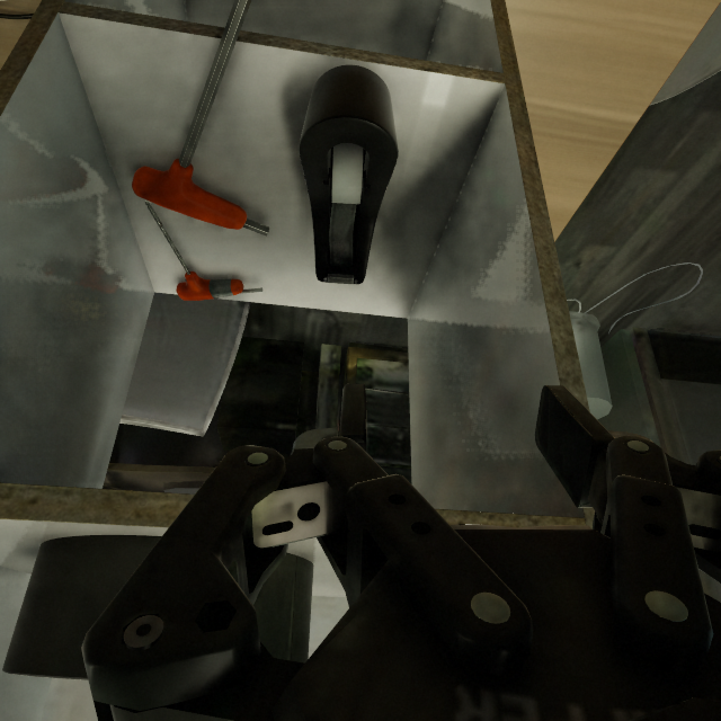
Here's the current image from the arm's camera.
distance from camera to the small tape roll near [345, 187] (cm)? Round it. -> Depth: 35 centimetres.
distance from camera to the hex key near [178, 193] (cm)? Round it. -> Depth: 41 centimetres.
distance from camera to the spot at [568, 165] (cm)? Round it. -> Depth: 79 centimetres.
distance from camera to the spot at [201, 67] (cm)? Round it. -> Depth: 34 centimetres.
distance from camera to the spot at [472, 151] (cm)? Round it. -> Depth: 40 centimetres.
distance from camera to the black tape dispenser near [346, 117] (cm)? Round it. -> Depth: 30 centimetres.
